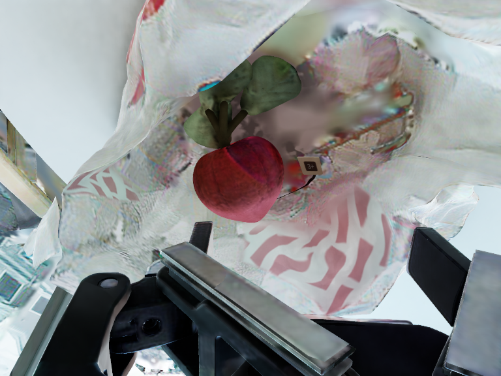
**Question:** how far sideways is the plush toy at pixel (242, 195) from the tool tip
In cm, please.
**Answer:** Estimate: 3.1 cm to the left.

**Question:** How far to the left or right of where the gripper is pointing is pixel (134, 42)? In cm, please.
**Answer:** Approximately 11.0 cm to the left.

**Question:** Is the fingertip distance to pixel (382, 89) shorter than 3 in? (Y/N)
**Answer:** N.

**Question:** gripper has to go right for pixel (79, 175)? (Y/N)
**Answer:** N.

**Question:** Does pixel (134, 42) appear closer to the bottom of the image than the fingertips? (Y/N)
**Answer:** N.

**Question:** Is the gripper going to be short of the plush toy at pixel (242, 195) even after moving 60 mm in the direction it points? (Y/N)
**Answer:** Y.

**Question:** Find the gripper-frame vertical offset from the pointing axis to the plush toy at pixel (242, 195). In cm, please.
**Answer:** Shift 2.4 cm down.

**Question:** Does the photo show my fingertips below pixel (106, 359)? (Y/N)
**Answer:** N.

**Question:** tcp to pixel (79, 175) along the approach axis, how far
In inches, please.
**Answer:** Still 4.5 in.

